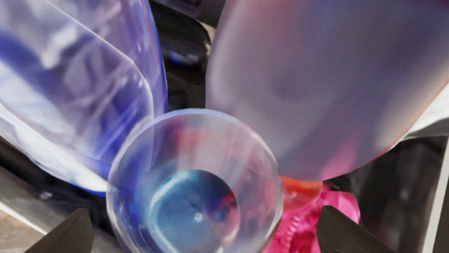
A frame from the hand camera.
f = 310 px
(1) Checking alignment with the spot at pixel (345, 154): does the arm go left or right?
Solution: right
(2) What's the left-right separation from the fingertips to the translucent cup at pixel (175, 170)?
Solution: left: 1.6 cm
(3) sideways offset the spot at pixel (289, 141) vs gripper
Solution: right: 3.7 cm
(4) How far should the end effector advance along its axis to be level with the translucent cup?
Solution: 6.8 cm
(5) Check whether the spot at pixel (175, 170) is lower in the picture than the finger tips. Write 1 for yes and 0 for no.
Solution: 0
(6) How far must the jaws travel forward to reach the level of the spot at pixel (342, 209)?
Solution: 4.8 cm
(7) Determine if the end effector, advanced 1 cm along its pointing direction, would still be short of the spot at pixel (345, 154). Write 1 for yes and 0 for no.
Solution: 1
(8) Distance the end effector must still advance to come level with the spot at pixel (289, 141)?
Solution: 3.2 cm
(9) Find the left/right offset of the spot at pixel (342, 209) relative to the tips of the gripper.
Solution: right: 8.0 cm
